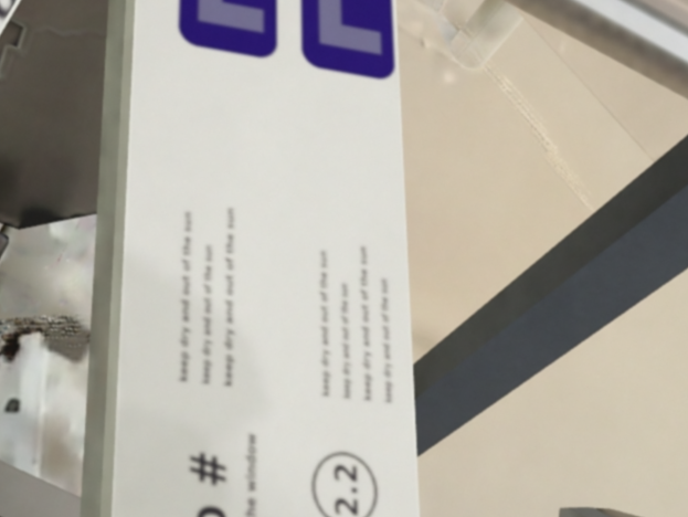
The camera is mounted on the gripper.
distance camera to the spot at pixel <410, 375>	249 mm
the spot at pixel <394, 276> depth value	256 mm
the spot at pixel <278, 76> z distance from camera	263 mm
